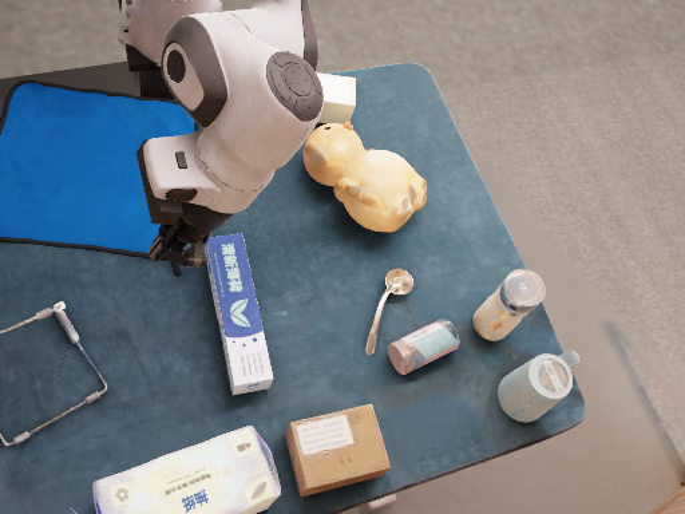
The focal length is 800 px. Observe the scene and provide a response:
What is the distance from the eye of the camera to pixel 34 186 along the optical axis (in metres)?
1.19

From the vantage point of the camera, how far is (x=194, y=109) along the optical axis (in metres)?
0.79

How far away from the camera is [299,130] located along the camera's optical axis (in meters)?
0.77

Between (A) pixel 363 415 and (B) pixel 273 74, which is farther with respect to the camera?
(A) pixel 363 415

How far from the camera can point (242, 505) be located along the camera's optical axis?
957mm

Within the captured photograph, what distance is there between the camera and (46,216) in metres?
1.18

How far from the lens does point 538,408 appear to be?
3.696 feet

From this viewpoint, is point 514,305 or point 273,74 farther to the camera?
point 514,305

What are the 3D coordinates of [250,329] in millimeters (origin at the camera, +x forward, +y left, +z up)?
(1113, 128, -102)

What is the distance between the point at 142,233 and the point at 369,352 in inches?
15.11

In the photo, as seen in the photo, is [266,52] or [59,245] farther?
[59,245]

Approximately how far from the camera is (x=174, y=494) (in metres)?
0.95

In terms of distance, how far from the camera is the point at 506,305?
3.701ft

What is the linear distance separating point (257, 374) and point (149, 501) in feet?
0.74

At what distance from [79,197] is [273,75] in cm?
55.9

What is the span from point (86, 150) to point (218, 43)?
533 millimetres

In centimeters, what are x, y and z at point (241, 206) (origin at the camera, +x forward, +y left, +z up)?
(86.6, 11.0, 5.5)
